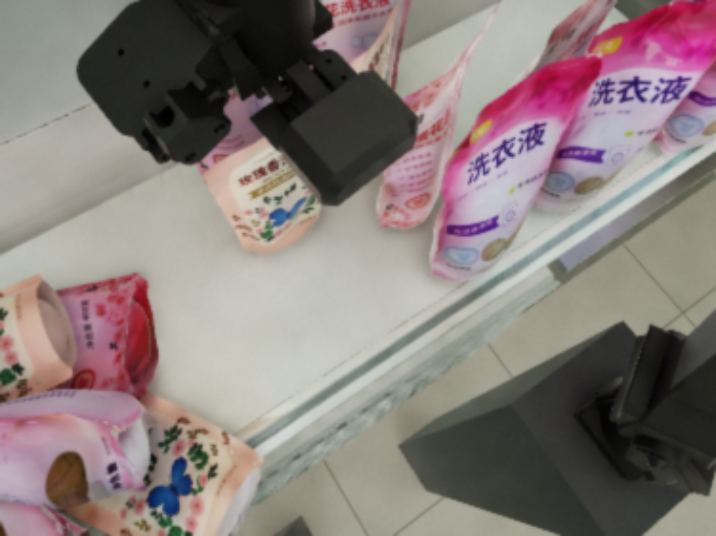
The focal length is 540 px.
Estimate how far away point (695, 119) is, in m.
0.52
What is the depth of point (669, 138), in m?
0.56
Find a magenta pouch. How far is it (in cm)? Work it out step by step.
Position in the image: (42, 460)
Opposite edges: (16, 398), (16, 503)
Apparent size = 503 - 398 = 105 px
Real size ~ 7.2 cm
Depth = focal length * real size / apparent size = 540 * 7.2 / 105 = 37.0 cm
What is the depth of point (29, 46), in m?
0.36
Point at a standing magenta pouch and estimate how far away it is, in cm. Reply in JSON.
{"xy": [526, 140], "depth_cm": 41.3}
